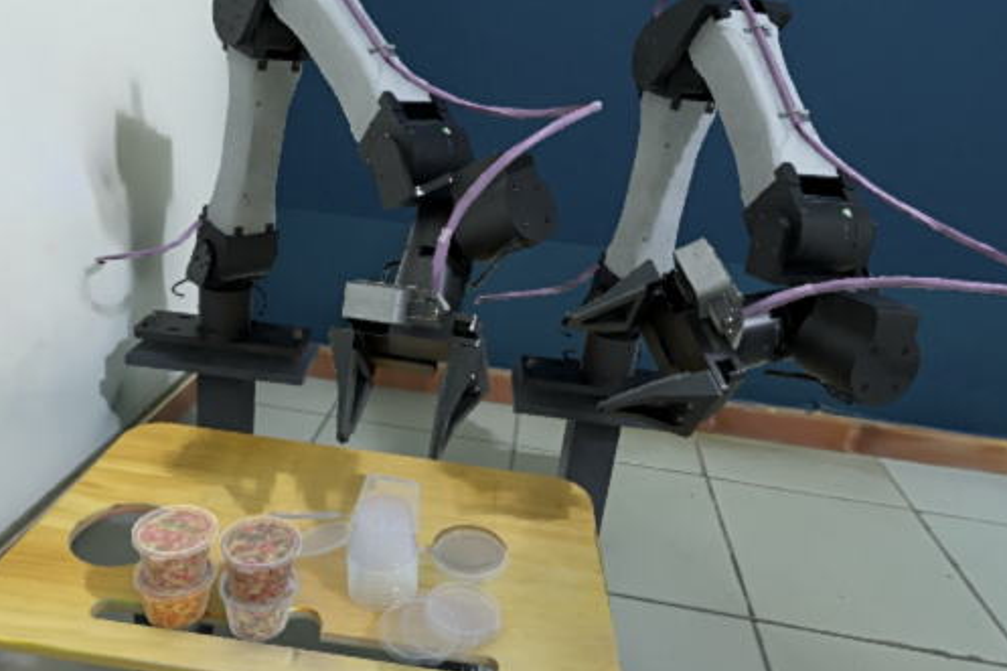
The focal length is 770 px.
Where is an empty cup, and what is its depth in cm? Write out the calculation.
Position in the image: (383, 491)
Opposite edges: (358, 498), (419, 508)
Apparent span = √((419 - 358)² + (508 - 498)²) = 62 px
True span ≈ 4.4 cm
Distance = focal length · true span / apparent span = 770 · 4.4 / 62 = 54.6 cm
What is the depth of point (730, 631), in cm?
87.4
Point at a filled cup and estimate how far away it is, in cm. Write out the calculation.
Position in the image: (274, 550)
Opposite edges: (260, 514), (260, 602)
Apparent span = 602 - 514 = 88 px
True span ≈ 5.7 cm
Distance = focal length · true span / apparent span = 770 · 5.7 / 88 = 49.9 cm
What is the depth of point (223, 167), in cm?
82.5
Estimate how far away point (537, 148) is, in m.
1.194
